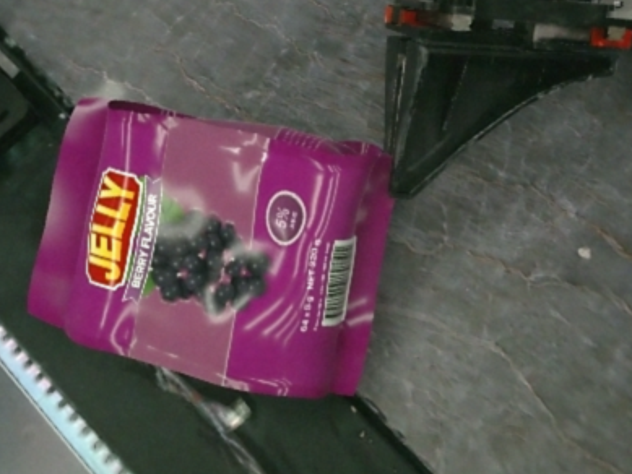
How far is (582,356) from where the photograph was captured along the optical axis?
0.451m

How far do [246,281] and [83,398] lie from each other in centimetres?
14.0

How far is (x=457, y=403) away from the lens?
1.481 ft

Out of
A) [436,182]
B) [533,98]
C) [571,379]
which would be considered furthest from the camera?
[436,182]

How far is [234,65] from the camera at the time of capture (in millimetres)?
528

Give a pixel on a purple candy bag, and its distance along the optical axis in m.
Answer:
(207,242), 0.411 m

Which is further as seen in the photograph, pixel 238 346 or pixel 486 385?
pixel 486 385

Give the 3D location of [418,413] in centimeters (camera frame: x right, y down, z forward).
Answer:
(5.7, 9.8, 45.2)

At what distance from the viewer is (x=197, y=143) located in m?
0.401

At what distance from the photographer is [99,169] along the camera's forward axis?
16.58 inches

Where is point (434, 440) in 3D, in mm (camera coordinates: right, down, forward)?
(65, 112, 447)

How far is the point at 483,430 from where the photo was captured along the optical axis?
44.6 cm

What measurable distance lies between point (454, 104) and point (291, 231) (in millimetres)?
101

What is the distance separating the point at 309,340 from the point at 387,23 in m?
0.165

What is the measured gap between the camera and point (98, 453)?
18.27 inches

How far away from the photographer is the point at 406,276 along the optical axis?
0.475 m

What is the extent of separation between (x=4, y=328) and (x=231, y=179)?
19.2 cm

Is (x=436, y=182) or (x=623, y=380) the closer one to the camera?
(x=623, y=380)
